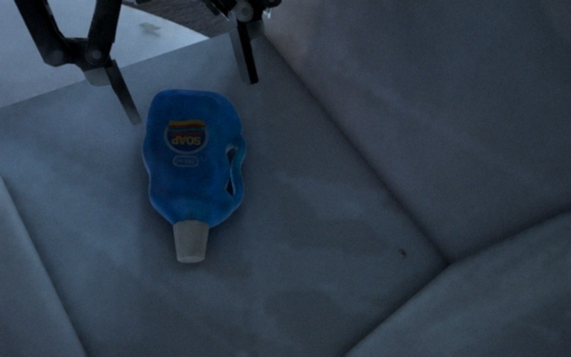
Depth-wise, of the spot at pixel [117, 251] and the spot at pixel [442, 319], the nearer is the spot at pixel [442, 319].
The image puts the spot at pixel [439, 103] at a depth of 24.3 cm.
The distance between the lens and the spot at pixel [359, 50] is 27.9 cm.
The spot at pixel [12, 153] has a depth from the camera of 26.9 cm.
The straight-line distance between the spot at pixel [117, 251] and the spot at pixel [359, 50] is 21.2 cm.
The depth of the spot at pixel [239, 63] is 27.1 cm.
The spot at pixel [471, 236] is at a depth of 27.1 cm.
